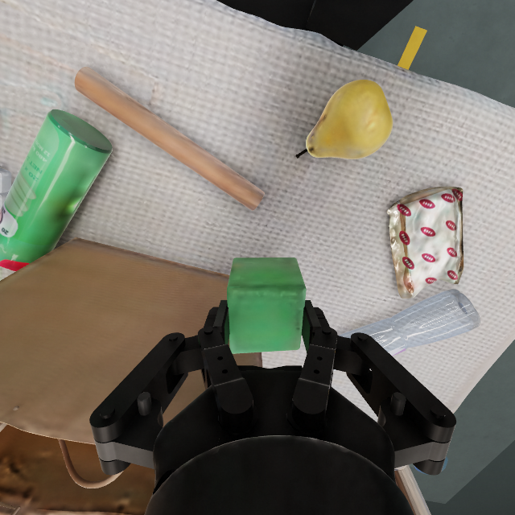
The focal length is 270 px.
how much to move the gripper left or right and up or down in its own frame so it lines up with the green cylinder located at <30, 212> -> left 274 millimeters, then up 51 millimeters
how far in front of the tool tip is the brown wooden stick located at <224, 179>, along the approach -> 179 millimeters
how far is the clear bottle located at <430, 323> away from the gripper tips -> 325 millimeters
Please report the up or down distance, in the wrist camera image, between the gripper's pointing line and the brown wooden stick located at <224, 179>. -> up 88 millimeters
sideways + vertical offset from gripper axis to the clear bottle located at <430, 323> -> right 249 millimeters, then down 115 millimeters
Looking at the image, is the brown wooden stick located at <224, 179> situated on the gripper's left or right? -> left
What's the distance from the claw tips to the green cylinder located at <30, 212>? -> 315 millimeters
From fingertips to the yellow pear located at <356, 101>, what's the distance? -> 229 millimeters
